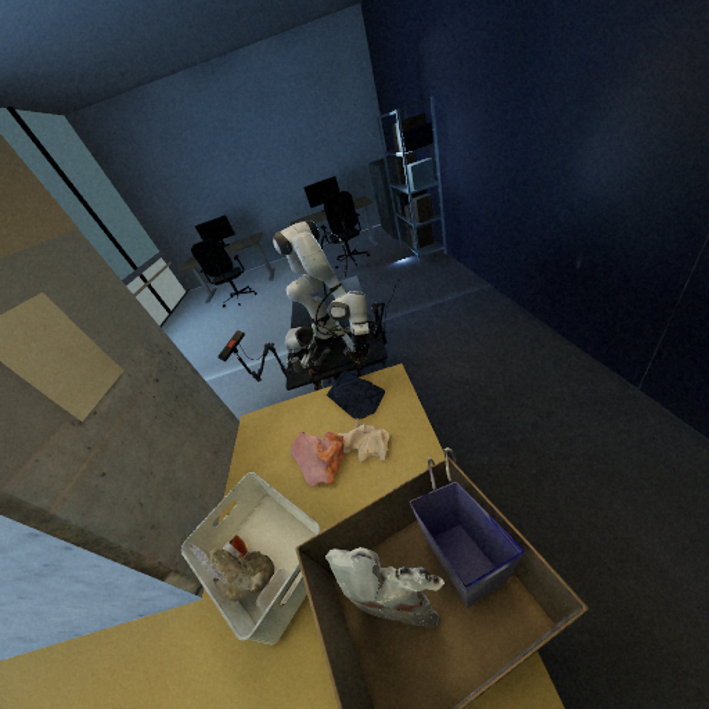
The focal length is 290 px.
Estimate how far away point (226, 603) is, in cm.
80.1
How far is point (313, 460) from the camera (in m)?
1.13
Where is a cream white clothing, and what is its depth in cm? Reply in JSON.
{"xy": [360, 439], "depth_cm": 120.2}
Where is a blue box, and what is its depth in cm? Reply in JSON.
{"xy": [481, 572], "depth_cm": 77.8}
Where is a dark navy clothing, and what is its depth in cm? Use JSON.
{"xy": [348, 389], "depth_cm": 145.2}
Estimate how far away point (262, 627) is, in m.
0.72
